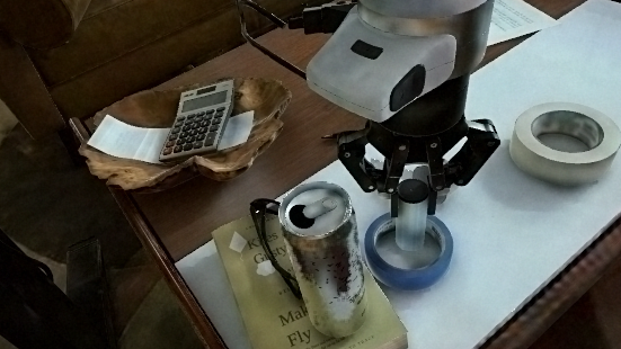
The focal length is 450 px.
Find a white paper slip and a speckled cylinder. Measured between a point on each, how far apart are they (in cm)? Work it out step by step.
White paper slip: pixel (111, 143), depth ≈ 67.7 cm
Speckled cylinder: pixel (320, 257), depth ≈ 32.4 cm
Difference across the image ≈ 32.4 cm
Depth difference = 67.7 - 32.4 = 35.3 cm
Distance = sqrt(difference across the image^2 + depth difference^2) = sqrt(32.4^2 + 35.3^2) = 47.9 cm
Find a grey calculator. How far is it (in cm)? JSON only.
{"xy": [200, 105], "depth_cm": 70.2}
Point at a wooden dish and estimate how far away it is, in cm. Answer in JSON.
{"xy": [260, 96], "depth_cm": 71.1}
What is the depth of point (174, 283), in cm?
51.6
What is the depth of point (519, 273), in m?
0.476
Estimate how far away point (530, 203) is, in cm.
53.5
